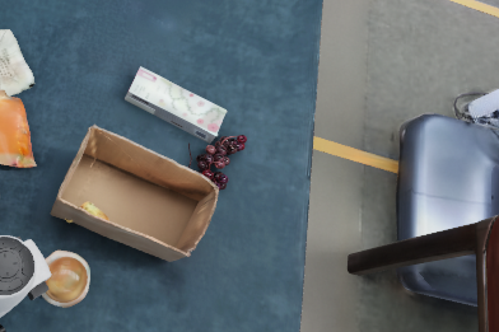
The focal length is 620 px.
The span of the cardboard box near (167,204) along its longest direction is 256 millimeters.
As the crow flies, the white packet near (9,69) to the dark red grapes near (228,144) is 439 millimeters.
